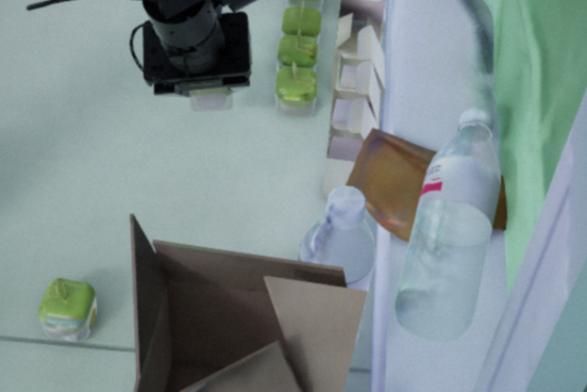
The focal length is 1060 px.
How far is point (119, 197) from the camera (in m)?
1.106
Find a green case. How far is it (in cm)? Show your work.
Location: (76, 299)
Opposite edges: (42, 297), (91, 307)
Apparent size = √((91 − 42)² + (307 − 297)²) = 50 px
Physical size ≈ 4.6 cm
Depth = focal length × physical size ÷ apparent size = 1060 × 4.6 ÷ 50 = 97.5 cm
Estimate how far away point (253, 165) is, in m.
1.147
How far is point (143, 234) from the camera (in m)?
0.845
